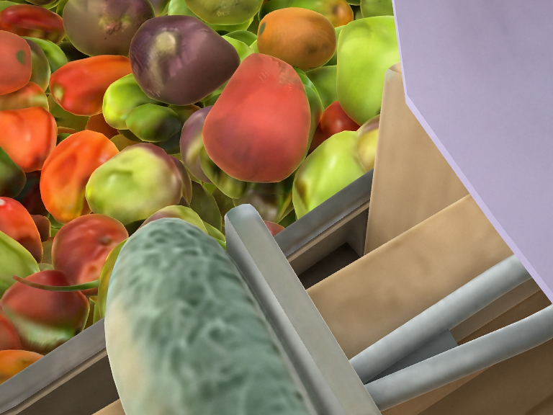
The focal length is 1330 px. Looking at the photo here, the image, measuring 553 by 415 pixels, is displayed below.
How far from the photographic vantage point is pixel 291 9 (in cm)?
69.9

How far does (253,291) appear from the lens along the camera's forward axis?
0.363m

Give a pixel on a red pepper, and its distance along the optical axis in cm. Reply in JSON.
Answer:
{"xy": [238, 122], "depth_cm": 57.1}

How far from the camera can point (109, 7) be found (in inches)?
27.19

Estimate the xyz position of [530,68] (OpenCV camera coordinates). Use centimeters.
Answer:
(3.6, -2.0, 18.7)

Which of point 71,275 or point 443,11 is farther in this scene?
point 71,275

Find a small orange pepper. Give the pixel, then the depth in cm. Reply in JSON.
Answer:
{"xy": [300, 50], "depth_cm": 68.8}

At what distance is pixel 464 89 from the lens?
175mm

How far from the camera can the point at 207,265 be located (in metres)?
0.359

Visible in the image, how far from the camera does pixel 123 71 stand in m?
0.685

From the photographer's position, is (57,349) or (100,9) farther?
(100,9)

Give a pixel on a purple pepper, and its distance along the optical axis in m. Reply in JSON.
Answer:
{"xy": [165, 73], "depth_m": 0.632}

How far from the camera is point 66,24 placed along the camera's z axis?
2.316ft

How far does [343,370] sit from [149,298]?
0.055 m

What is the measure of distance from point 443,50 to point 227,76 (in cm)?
47.0

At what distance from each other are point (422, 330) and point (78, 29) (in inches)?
15.01

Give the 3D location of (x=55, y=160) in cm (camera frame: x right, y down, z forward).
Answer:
(-10.6, -2.2, 63.4)

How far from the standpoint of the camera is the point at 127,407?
0.348 m

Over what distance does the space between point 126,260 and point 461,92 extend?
0.201 m

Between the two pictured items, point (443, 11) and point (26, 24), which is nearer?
point (443, 11)
